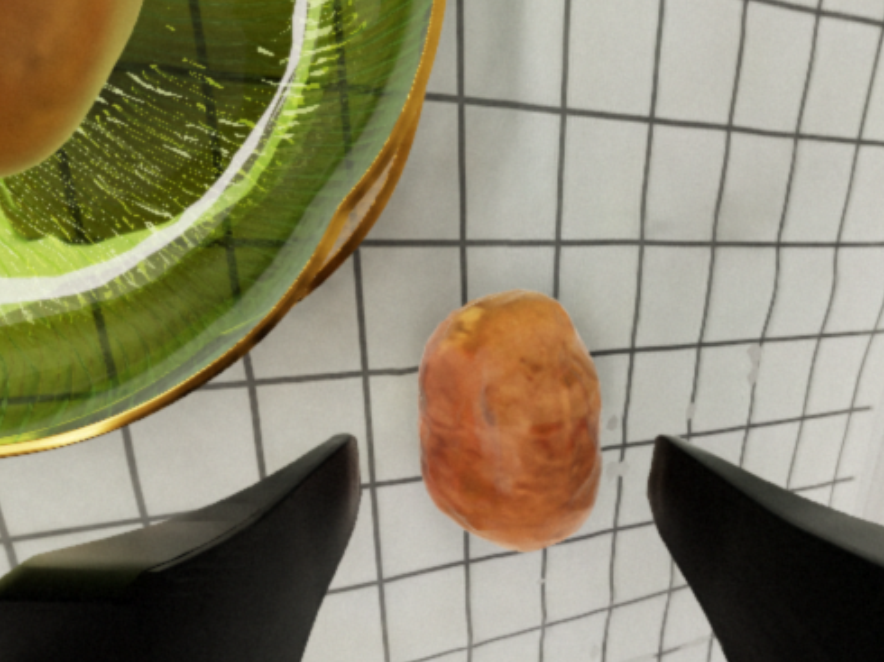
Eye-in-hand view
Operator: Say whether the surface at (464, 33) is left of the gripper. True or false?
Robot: true
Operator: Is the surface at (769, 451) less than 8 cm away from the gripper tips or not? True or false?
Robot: false
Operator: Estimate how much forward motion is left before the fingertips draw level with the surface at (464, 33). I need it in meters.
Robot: 0.058 m
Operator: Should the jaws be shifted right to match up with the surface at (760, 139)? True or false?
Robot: true
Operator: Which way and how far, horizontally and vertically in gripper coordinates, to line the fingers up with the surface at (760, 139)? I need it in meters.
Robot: 0.117 m right, 0.102 m up
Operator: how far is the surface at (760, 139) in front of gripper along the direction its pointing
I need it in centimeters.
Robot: 9.9 cm
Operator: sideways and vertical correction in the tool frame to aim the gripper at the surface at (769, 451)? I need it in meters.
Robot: 0.156 m right, 0.055 m down
